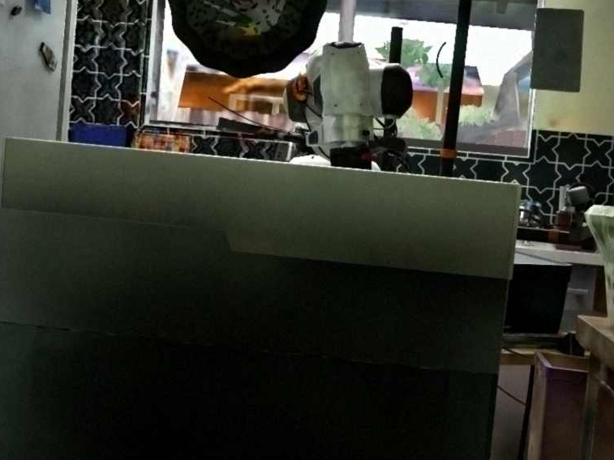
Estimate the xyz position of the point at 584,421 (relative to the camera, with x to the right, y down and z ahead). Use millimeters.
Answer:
(521, 361, 1587)

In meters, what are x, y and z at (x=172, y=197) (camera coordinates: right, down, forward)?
(-0.194, -0.048, 1.258)

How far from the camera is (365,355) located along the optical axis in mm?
1232

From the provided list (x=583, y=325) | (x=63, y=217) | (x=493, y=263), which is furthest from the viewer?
(x=583, y=325)

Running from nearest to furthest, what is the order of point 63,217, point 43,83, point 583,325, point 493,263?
point 493,263 → point 63,217 → point 583,325 → point 43,83

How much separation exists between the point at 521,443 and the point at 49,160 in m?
1.951

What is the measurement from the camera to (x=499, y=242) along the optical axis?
1196 millimetres

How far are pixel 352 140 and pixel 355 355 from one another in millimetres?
398

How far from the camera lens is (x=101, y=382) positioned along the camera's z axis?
1282 millimetres

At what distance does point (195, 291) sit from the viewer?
1.260m

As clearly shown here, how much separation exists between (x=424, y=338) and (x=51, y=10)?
3.873 feet

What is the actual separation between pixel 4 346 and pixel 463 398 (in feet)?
2.228

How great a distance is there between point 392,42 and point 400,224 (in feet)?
4.620

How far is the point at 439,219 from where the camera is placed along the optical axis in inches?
47.46

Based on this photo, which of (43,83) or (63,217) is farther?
(43,83)

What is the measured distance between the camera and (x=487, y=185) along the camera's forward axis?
3.915 ft

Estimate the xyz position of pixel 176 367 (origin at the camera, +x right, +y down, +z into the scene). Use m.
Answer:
(-0.190, 0.201, 1.268)

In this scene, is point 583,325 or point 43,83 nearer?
point 583,325

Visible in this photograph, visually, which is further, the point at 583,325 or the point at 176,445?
the point at 583,325

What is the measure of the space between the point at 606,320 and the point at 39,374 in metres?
1.008

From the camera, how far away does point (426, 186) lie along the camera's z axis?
3.955 feet

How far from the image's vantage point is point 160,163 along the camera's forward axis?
49.50 inches

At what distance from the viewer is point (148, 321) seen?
50.06 inches
